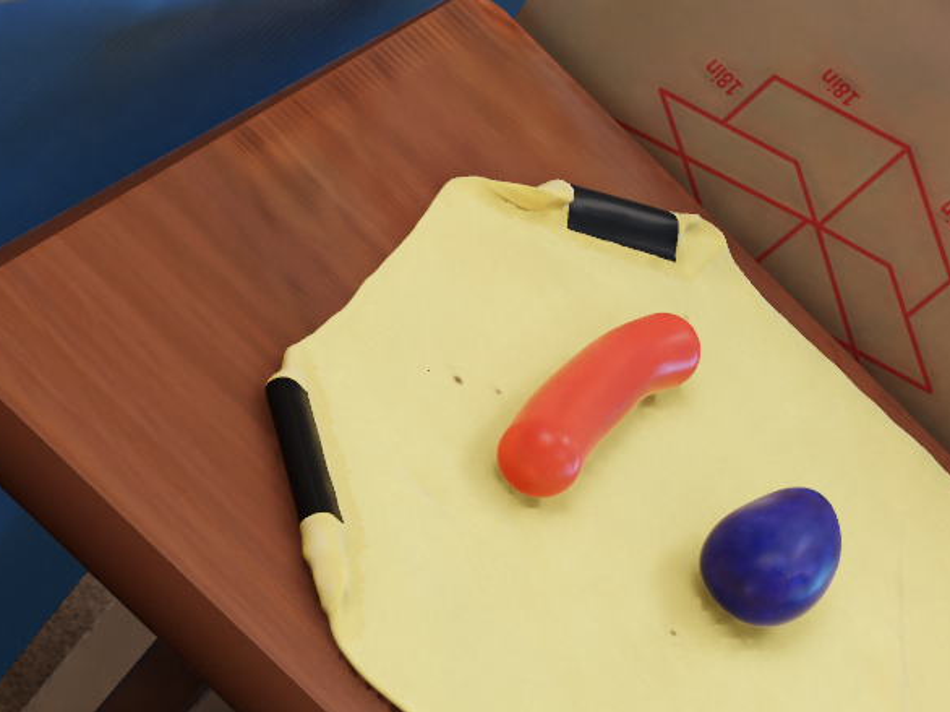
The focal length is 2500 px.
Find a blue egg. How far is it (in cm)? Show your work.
Position in the image: (783, 578)
Opposite edges: (746, 503), (803, 616)
Span in the image = √((803 − 746)² + (616 − 503)²) = 127 px
Physical span ≈ 3.9 cm
Depth = focal length × physical span / span in the image = 2500 × 3.9 / 127 = 76.8 cm
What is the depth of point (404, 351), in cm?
74.7
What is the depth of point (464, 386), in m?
0.76
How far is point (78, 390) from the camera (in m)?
0.65
